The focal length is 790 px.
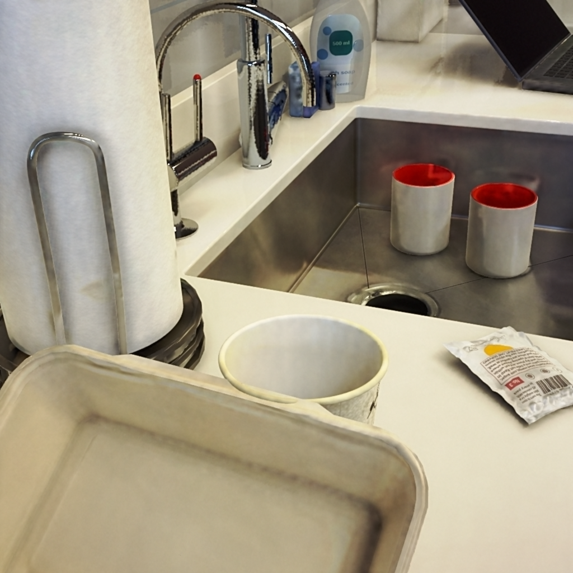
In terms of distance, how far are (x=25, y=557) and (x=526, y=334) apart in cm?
41.2

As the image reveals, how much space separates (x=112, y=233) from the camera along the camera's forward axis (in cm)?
50.7

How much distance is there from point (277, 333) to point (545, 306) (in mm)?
628

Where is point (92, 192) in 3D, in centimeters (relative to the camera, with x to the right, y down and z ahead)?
(-12.4, -6.0, 50.6)

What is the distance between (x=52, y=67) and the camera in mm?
463

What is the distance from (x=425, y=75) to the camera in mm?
1326

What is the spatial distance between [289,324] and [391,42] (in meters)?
1.207

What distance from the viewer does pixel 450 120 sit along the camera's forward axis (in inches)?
45.46

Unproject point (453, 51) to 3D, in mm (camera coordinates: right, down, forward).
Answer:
(311, -438, 1466)

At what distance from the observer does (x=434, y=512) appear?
47.7 centimetres

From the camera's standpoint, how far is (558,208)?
3.802 feet

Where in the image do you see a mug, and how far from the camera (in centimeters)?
(424, 188), 106.9 centimeters

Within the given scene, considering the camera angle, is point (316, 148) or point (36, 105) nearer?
point (36, 105)

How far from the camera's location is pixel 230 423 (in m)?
0.409

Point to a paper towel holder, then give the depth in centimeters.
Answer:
(46, 243), 49.7 centimeters

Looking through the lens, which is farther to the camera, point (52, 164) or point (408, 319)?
point (408, 319)

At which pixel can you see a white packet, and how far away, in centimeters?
(510,371), 57.7 centimeters

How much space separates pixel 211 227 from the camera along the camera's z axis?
0.838 metres

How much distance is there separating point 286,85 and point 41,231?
722 mm

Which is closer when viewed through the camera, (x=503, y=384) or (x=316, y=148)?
(x=503, y=384)
